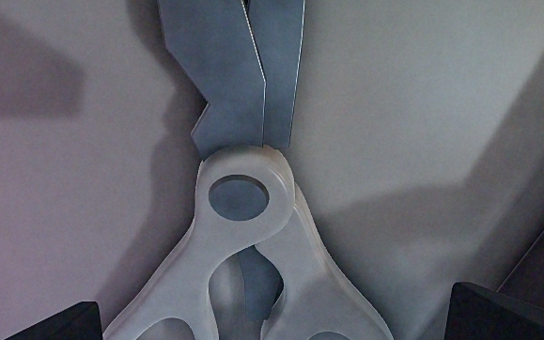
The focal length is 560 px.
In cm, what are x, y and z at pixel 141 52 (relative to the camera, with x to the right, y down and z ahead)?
(-3.0, -2.7, 13.0)

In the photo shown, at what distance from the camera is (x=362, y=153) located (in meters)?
0.148

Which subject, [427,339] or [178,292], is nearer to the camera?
[178,292]

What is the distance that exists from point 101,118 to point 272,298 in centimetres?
7.6

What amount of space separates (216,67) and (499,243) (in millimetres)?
102

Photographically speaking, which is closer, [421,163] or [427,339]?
[421,163]

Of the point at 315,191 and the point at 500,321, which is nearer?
the point at 500,321

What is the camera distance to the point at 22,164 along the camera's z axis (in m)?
0.147

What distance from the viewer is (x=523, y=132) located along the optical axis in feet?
0.480

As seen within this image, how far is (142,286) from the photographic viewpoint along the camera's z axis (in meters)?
0.176

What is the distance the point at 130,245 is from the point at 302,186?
5.5 cm

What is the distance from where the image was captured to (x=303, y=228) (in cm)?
15.0

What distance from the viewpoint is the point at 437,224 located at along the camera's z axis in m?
0.164

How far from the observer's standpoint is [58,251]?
0.544 feet

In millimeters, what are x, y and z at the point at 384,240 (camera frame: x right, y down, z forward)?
(33, 21, 167)

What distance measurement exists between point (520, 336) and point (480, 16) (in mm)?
81

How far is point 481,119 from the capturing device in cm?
14.4
